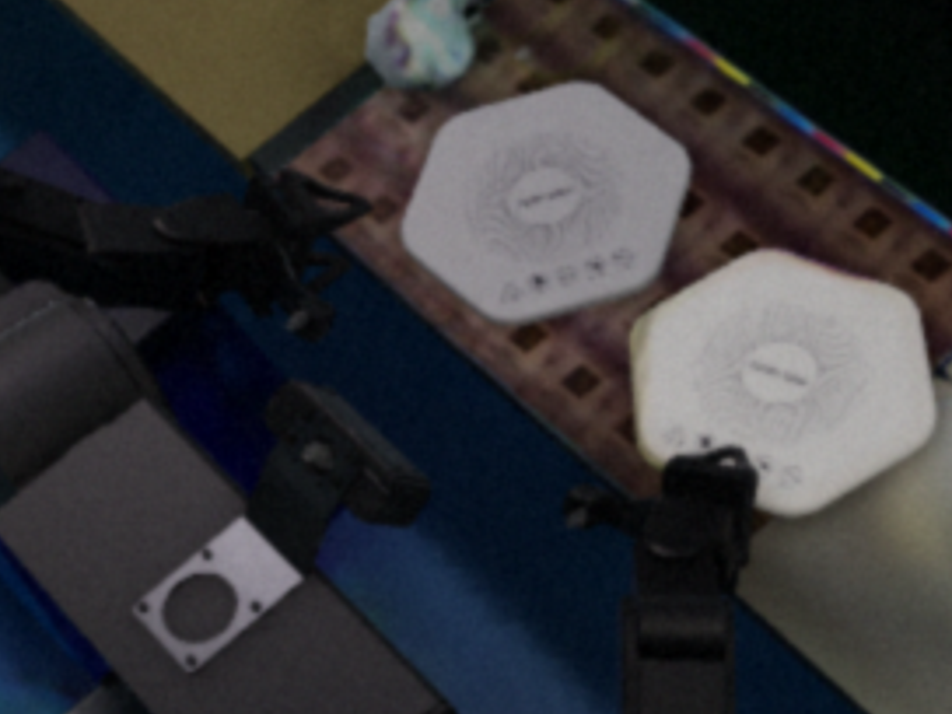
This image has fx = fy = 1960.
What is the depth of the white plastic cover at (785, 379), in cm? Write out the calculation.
True span ≈ 26.3 cm
Endpoints: (647, 458), (916, 305)
Span in the image = sqrt((916 - 647)^2 + (458 - 305)^2) = 309 px
Distance = focal length * true span / span in the image = 1960 * 26.3 / 309 = 166.8 cm
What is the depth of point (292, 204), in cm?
156.2
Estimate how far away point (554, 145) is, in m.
1.758
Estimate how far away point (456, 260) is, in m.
1.717
